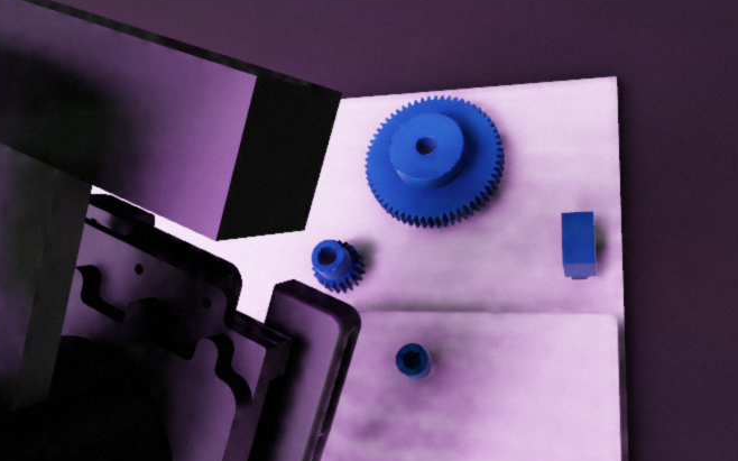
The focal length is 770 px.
Taking depth into account, what's the distance between the small blue fastener at pixel (420, 367) and the small blue toothed cylinder at pixel (342, 274) (centimetres)? Return JSON. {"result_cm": 6.1}
Taking depth into account, what's the distance between the spot at (55, 217) and the blue gear disc at pixel (437, 183) (centimetres)? Return JSON. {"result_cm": 22.0}
Taking depth into account, what's the distance between the spot at (501, 176) and the blue block at pixel (579, 254) (centimetres)? Return JSON. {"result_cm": 6.3}
Taking depth into account, what's the distance between the spot at (508, 30) and the spot at (573, 236) (centimetres)? Return JSON. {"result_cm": 12.8}
Taking depth into account, what's the distance between the spot at (732, 89) and the spot at (52, 264) (centimetres)? Return JSON. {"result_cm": 29.8}
i need the depth for the small blue toothed cylinder at pixel (342, 274)
Report lengths in centimetres. Return JSON. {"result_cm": 33.4}
What depth would a depth sensor at the camera report for the small blue fastener at pixel (420, 367) (centimetres)? Return JSON. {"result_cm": 29.3}
depth check: the blue block at pixel (579, 254) vs the spot at (501, 129), which is farther
Return JSON. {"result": "spot at (501, 129)"}
